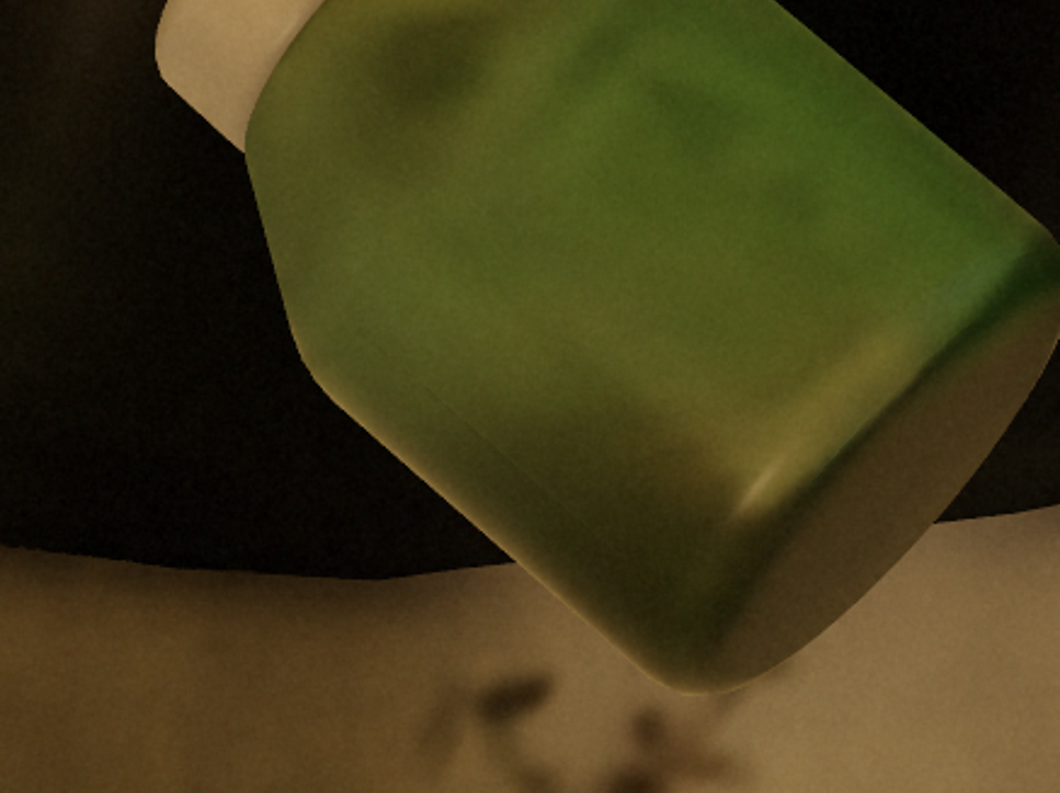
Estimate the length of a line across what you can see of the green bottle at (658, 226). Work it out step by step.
Real span ~ 5.2 cm
Edge pixels: (431, 487), (822, 40)
Apparent span = sqrt((822 - 431)**2 + (487 - 40)**2) = 594 px
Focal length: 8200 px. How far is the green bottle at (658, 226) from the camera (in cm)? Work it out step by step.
Depth = focal length * real span / apparent span = 8200 * 5.2 / 594 = 71.8 cm
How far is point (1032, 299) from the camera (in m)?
0.707
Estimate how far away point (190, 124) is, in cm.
81.2
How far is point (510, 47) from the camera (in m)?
0.706
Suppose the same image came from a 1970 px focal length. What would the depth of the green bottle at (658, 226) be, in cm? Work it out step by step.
Depth = focal length * real span / apparent span = 1970 * 5.2 / 594 = 17.2 cm
